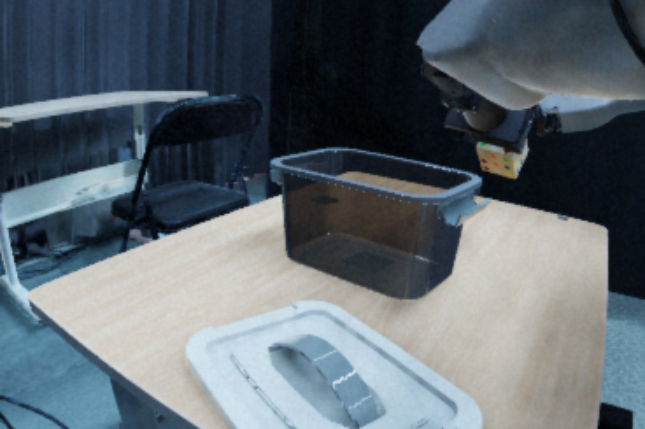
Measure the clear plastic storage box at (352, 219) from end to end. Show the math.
Actual size ≈ 21.7 cm
Opposite edges: (282, 205), (458, 240)
Size in the image = √((458 - 282)² + (240 - 205)²) = 179 px
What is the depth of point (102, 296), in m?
0.479
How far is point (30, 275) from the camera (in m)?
1.713
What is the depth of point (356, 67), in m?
1.904
